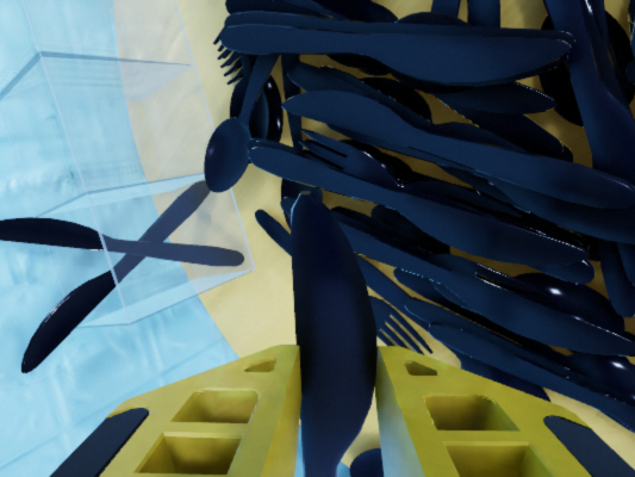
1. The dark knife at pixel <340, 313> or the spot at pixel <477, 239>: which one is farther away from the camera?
spot at pixel <477, 239>
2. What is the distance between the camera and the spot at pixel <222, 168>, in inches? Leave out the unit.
11.0
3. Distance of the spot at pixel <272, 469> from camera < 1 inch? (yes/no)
No
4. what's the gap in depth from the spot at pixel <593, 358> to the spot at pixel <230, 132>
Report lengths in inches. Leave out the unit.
2.9
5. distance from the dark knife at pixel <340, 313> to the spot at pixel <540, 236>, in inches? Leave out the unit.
4.8
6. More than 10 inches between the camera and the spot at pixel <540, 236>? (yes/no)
No
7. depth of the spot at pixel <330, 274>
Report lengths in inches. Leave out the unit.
3.2
